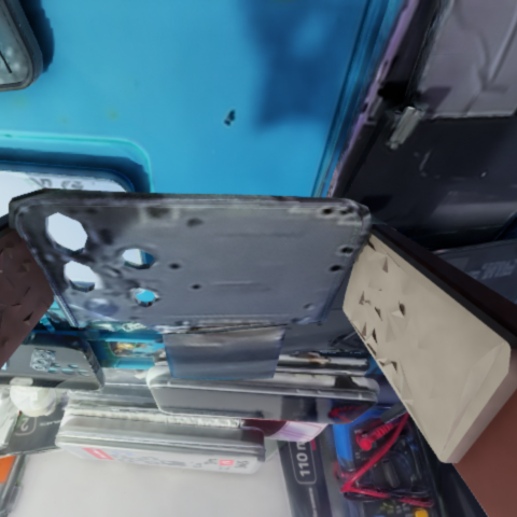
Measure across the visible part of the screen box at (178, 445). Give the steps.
Actual size ≈ 18.8 cm
Endpoints: (56, 436), (264, 452)
Size in pixels = √((264 - 56)² + (452 - 436)²) = 209 px
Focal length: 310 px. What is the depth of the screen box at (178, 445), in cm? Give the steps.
Distance = focal length × actual size / size in pixels = 310 × 18.8 / 209 = 27.9 cm
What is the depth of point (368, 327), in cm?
6.6
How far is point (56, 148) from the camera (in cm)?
11.6
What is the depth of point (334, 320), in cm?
15.6
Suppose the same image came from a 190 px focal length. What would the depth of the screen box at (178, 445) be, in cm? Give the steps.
Distance = focal length × actual size / size in pixels = 190 × 18.8 / 209 = 17.1 cm
